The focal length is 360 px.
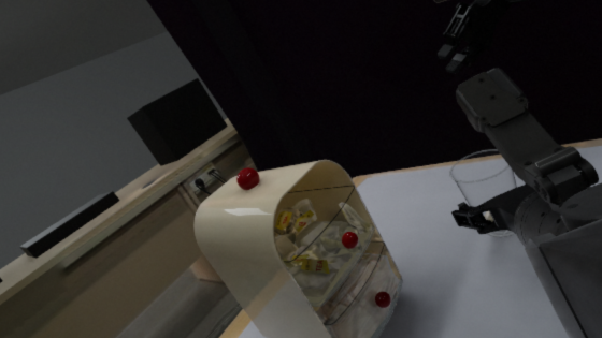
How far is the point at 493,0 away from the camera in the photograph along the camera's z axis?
510 millimetres

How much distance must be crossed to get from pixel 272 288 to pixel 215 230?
87 millimetres

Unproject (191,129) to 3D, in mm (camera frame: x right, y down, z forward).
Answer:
(-656, -237, 2142)

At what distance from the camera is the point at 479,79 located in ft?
0.997

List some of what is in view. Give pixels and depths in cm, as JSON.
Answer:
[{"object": "cream drawer cabinet", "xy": [245, 241], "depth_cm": 34.7}]

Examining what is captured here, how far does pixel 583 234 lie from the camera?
0.137 m

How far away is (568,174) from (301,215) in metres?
0.295

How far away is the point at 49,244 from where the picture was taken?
1596 mm

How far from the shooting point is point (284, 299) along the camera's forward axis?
360 millimetres

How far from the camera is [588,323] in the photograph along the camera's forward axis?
0.472 feet

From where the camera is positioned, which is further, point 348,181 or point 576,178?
point 348,181

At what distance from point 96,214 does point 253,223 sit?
1699mm

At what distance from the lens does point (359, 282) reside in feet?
1.302

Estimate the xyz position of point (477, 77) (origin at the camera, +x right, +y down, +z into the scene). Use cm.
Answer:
(15.1, -7.8, 30.6)

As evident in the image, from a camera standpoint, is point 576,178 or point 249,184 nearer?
point 576,178

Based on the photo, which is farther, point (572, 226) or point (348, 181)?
point (348, 181)

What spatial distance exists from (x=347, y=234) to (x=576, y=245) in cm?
22.0

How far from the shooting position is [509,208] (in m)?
0.331
